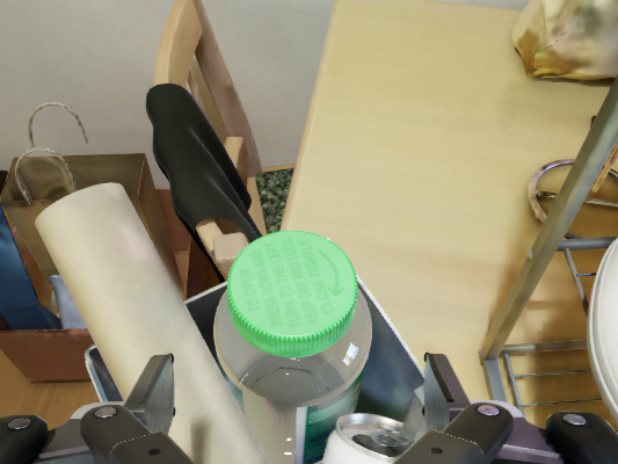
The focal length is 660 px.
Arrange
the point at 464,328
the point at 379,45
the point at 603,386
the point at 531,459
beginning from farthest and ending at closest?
the point at 379,45 > the point at 464,328 > the point at 603,386 > the point at 531,459

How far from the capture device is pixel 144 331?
0.973 ft

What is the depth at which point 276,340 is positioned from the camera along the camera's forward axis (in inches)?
11.01

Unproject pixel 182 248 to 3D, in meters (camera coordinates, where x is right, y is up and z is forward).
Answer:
(-0.320, -0.043, 1.664)

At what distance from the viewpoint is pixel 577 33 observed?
2.885 ft

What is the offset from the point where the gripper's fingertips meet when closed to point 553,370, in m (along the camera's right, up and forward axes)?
(0.264, -0.103, 0.490)

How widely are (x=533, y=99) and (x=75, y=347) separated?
981mm

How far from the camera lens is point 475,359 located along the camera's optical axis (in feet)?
2.32

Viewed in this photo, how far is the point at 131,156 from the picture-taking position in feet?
3.96

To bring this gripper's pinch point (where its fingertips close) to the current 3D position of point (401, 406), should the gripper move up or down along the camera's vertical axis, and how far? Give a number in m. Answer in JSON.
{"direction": "down", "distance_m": 0.052}

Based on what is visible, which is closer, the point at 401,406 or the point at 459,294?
the point at 401,406

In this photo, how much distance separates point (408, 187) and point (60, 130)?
989 millimetres

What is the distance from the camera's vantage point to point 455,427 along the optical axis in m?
0.15

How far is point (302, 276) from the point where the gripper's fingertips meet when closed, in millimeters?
88

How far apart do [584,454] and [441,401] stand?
0.141ft

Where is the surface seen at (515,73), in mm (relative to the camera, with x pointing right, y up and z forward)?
(302, 232, 963)

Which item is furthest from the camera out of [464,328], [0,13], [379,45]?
[0,13]

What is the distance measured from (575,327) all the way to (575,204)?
1.003 ft

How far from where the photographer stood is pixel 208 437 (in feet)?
0.95

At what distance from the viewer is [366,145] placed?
88.2 centimetres

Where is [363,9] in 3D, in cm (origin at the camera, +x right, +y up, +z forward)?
(8.7, 35.3, 104.5)

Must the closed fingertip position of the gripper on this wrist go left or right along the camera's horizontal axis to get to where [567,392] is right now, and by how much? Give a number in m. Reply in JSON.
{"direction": "right", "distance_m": 0.273}

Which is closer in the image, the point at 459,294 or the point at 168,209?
the point at 459,294

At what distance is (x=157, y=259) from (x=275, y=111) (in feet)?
3.47

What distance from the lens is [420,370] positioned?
0.33 metres

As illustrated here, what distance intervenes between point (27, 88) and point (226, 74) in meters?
0.61

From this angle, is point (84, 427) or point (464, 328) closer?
point (84, 427)
